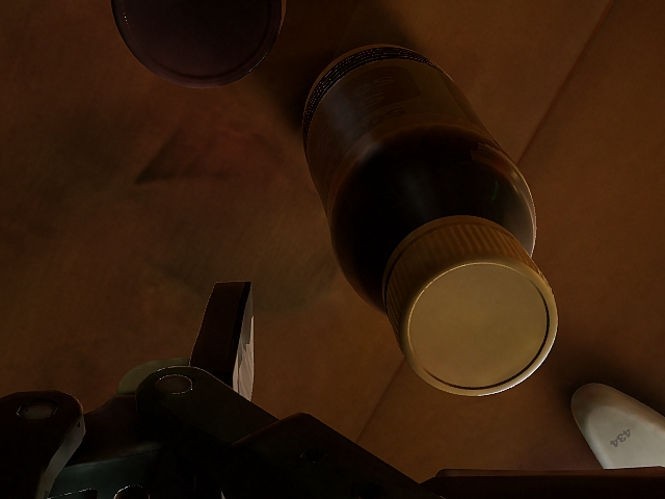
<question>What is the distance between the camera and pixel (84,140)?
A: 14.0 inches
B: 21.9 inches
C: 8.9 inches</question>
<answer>A</answer>
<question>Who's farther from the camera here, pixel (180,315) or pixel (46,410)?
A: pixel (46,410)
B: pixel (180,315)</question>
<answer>B</answer>
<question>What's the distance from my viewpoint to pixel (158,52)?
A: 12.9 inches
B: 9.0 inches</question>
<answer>B</answer>
